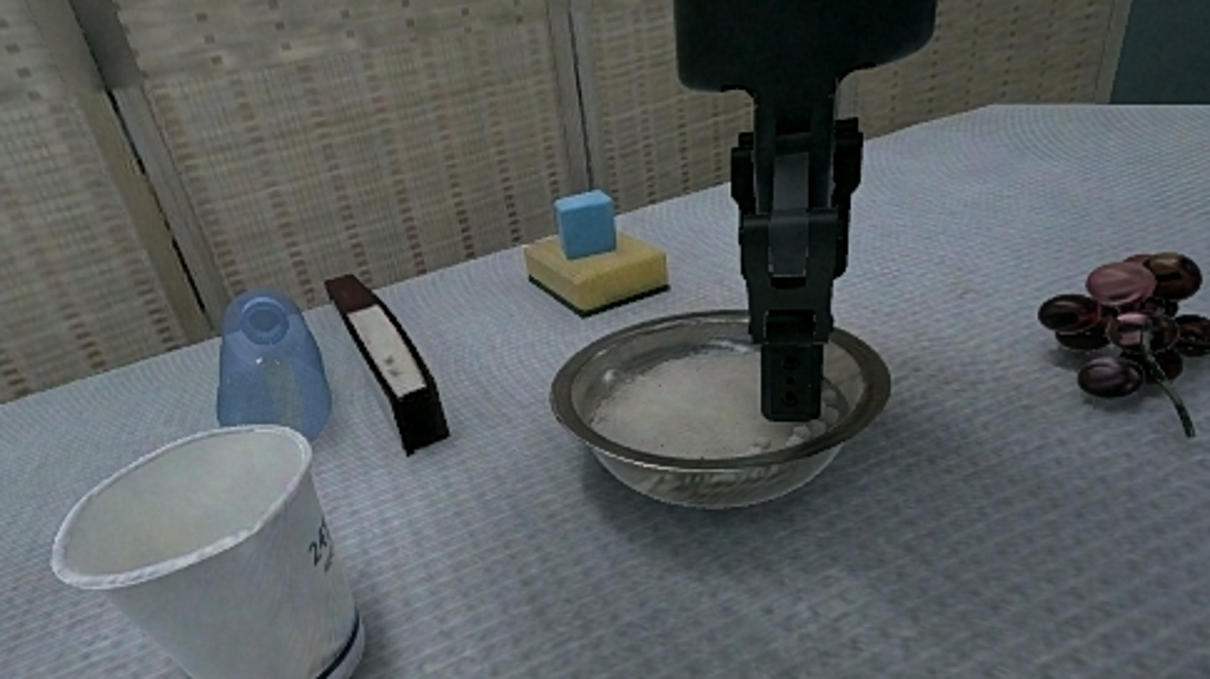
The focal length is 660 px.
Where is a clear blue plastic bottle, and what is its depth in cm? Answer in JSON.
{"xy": [280, 373], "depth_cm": 34.9}
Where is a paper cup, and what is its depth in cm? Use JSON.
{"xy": [228, 610], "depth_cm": 18.5}
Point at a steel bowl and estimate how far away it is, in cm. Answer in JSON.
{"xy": [747, 478], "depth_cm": 23.8}
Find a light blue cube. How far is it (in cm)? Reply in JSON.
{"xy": [580, 235], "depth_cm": 47.4}
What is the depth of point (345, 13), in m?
0.632
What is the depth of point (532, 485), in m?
0.303
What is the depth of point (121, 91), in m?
0.561
